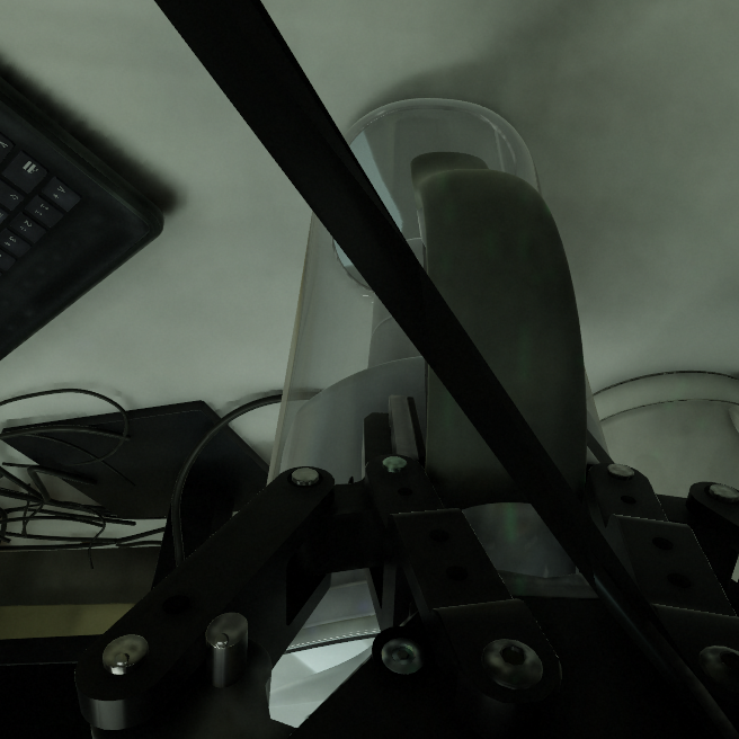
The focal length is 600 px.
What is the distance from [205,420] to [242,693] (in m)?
0.488

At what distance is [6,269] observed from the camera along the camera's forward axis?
36.9 centimetres

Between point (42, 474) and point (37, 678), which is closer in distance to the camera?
point (37, 678)

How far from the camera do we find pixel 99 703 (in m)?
0.071

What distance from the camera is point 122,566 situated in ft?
3.055

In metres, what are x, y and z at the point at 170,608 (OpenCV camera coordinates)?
(-0.028, 0.034, 0.085)

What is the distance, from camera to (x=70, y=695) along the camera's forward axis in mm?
488

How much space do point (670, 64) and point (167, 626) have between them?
313mm

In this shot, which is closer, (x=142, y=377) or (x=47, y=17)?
(x=47, y=17)

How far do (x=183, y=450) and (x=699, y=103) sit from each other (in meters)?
0.512

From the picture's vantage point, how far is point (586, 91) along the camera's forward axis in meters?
0.292

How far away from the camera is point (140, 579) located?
91.2cm

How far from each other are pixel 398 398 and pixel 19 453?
62.6cm

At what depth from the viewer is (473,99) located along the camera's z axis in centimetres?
29.7

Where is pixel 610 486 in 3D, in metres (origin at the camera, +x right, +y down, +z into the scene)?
(0.049, 0.024, 0.122)

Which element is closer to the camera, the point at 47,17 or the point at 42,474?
the point at 47,17

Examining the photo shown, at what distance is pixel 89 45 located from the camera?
0.281 meters
